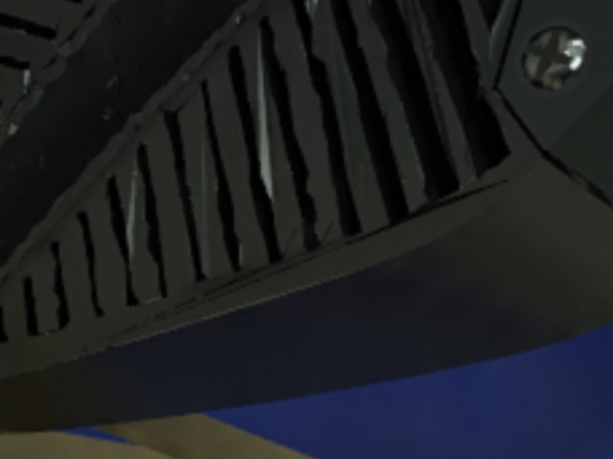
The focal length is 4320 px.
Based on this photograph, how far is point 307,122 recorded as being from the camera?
0.30m

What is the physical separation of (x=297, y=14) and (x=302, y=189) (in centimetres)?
1.3

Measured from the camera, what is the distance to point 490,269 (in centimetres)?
30.3

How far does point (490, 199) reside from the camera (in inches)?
11.60

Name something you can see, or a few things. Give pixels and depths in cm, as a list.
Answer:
- stirrer (194,436): 35.5 cm

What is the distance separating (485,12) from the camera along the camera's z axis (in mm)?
301

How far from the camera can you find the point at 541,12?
0.974ft

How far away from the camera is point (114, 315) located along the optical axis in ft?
1.02

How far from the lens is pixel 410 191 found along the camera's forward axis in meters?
0.30

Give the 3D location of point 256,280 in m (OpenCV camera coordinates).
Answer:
(-0.004, 0.004, 0.305)

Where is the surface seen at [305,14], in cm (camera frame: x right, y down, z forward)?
(0.0, -1.5, 30.9)

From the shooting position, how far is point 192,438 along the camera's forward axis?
13.92 inches

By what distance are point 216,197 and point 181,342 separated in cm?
1.1
